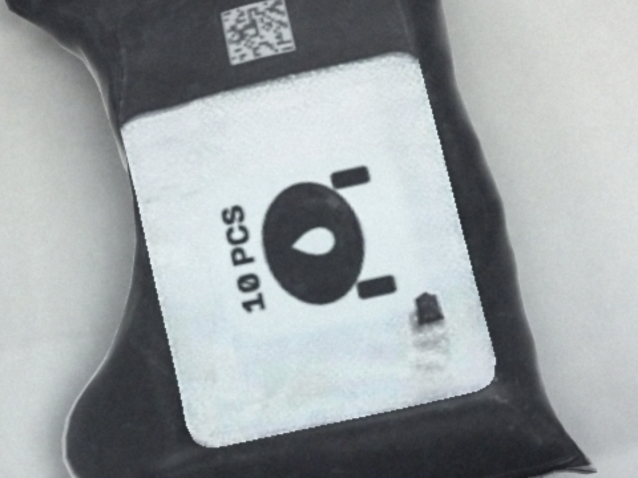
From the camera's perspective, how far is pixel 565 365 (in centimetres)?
40.8

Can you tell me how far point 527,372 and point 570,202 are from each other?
51mm

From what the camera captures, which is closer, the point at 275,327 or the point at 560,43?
the point at 275,327

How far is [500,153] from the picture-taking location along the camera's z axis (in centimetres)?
42.0

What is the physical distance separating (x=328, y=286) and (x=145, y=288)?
0.032m

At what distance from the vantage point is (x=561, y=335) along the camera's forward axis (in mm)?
410

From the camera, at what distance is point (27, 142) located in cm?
42.1

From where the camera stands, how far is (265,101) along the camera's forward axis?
392 millimetres

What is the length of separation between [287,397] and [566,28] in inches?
3.98

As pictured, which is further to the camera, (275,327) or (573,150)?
(573,150)

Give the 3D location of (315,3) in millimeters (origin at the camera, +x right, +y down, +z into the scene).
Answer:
(-1, -43, 400)

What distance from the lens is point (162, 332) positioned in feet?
1.250

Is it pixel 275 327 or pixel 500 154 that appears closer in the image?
pixel 275 327

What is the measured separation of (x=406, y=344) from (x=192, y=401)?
0.038 metres

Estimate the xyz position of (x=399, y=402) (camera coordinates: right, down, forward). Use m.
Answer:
(0.014, 0.028, 0.374)

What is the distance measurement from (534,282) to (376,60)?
0.054m

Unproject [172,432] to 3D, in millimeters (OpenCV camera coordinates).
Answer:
(-25, 33, 378)

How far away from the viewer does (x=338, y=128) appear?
389 millimetres

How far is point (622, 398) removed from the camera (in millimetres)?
407

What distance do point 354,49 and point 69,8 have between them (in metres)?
0.055

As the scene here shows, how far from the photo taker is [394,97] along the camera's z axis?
1.282 ft
